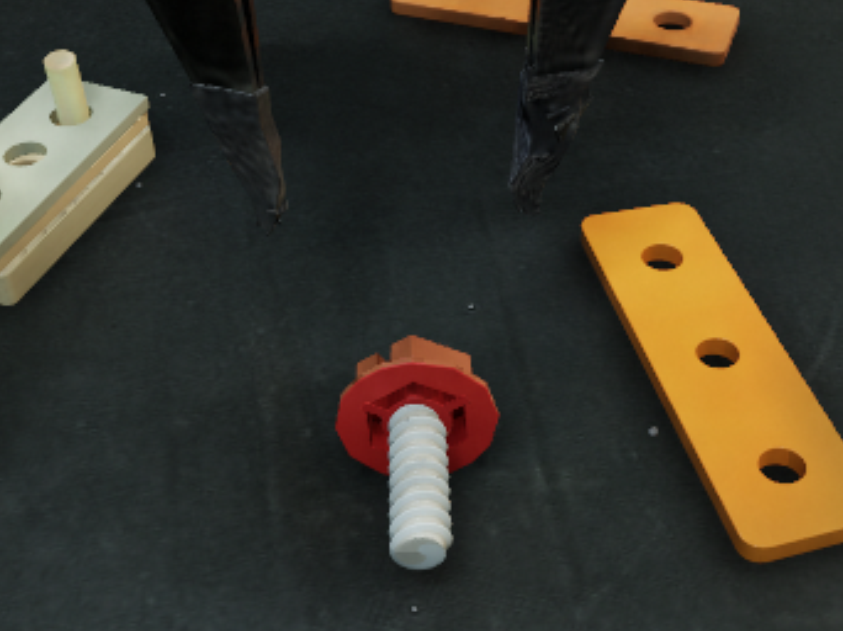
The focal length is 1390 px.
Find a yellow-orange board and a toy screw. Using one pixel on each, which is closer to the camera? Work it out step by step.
Yellow-orange board: at (664, 306), depth: about 33.3 cm
Toy screw: at (422, 439), depth: about 27.9 cm
Depths: 27.9 < 33.3
Answer: toy screw
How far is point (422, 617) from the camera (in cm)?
27.3
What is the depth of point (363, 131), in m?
0.402
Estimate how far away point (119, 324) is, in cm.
33.9
